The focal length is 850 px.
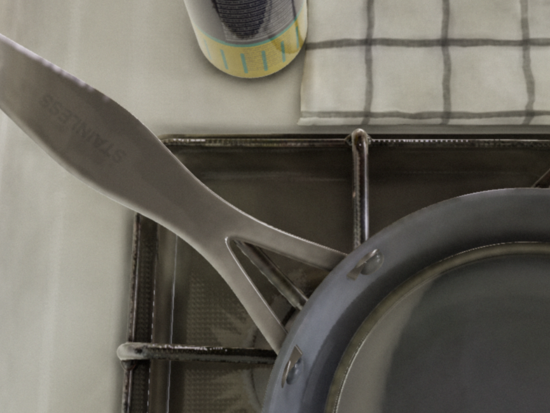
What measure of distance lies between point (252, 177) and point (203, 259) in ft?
0.163

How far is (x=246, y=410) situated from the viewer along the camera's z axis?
41.6 cm

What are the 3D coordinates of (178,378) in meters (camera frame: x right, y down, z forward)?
(-0.048, 0.085, 0.422)

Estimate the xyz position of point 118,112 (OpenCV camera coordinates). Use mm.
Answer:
(-59, -35, 317)

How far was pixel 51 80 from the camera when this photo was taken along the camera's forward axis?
0.316 meters

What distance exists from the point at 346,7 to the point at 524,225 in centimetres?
15.4

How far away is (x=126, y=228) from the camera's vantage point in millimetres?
419

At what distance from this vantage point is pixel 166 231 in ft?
1.402

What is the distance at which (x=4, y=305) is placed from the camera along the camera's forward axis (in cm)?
40.4

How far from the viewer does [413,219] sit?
1.084 ft

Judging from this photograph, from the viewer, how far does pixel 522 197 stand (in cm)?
33.2

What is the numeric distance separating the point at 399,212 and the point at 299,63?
0.091m

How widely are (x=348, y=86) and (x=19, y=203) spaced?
17.3 centimetres

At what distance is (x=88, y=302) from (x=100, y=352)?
25 millimetres

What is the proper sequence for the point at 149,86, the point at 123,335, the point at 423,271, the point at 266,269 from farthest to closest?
the point at 149,86 → the point at 123,335 → the point at 266,269 → the point at 423,271

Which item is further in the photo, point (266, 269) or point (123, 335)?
point (123, 335)

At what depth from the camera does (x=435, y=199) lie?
435 mm

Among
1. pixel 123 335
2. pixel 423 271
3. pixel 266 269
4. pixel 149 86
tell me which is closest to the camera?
pixel 423 271

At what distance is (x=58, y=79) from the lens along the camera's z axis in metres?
0.317

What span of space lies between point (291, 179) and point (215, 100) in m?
0.057

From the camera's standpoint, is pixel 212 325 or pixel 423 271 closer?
pixel 423 271

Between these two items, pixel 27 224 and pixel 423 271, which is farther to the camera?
pixel 27 224

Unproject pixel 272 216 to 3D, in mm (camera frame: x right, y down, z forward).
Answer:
(-1, 5, 438)
